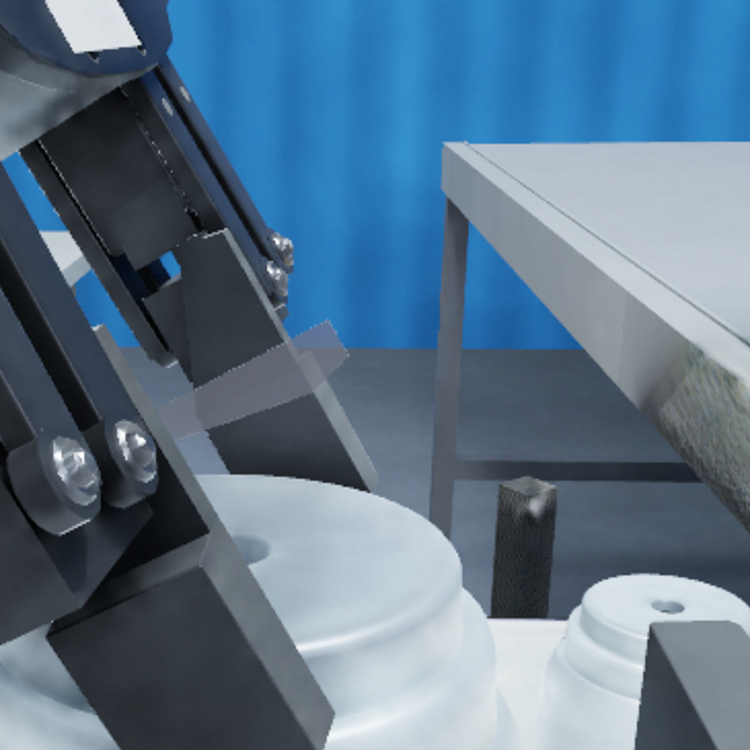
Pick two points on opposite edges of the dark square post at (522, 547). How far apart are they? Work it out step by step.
Real size ≈ 5.0 cm
Endpoints: (495, 546), (552, 550)
Size in pixels = √((552 − 495)² + (550 − 546)²) = 57 px
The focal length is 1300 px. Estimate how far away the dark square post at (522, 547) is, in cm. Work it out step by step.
Distance from the camera = focal length × real size / size in pixels = 1300 × 5.0 / 57 = 114.0 cm
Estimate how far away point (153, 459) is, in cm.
9.6
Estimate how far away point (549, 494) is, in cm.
113.2
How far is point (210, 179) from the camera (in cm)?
15.8
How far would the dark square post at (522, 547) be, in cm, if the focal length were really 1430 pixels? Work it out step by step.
Distance from the camera = focal length × real size / size in pixels = 1430 × 5.0 / 57 = 125.4 cm
